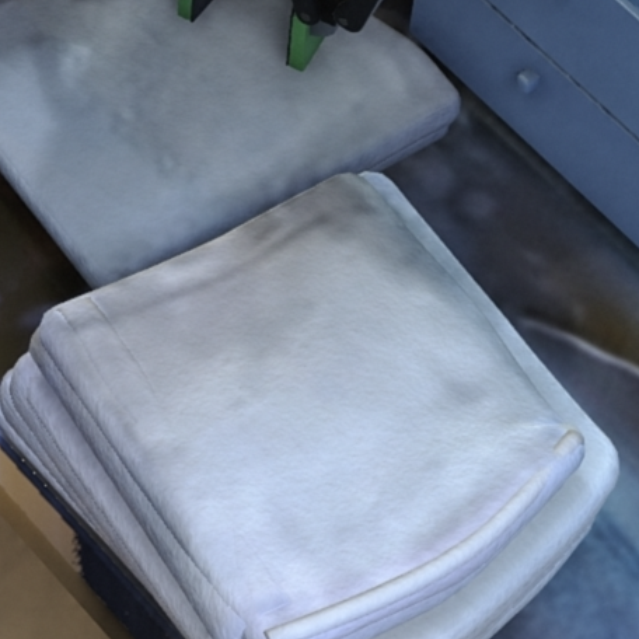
As the crow flies, the towel at pixel (x=369, y=451) to the point at (x=65, y=219) is 20.4 cm.
The depth of the towel at pixel (x=369, y=451) is 90.4 cm.
A string stretched from the point at (x=585, y=599) to the point at (x=443, y=170) would measure 22.1 cm.
The depth of the point at (x=601, y=443) is 95.2 cm.
The range from the camera to the point at (x=585, y=599) is 98.2 cm.
The range from the camera to the point at (x=611, y=390) is 103.8 cm.
Measured in 3D, the distance from the point at (x=611, y=390) to the point at (x=32, y=499) is 25.1 cm.
The distance between the camera and the point at (x=65, y=219) comes out to 103.5 cm.
